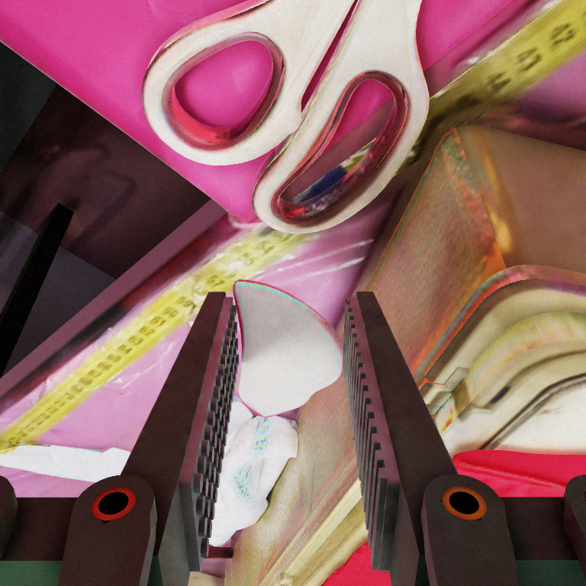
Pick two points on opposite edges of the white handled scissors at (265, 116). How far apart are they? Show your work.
Real size ≈ 8.4 cm
Endpoints: (145, 116), (427, 116)
Apparent size = 427 - 145 = 282 px
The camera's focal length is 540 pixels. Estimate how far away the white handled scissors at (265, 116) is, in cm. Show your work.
Distance from the camera = focal length * real size / apparent size = 540 * 8.4 / 282 = 16.1 cm
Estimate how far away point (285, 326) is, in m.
0.149
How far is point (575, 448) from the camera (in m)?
0.159
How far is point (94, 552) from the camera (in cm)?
6.8
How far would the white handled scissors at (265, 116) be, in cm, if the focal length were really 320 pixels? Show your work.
Distance from the camera = focal length * real size / apparent size = 320 * 8.4 / 282 = 9.5 cm
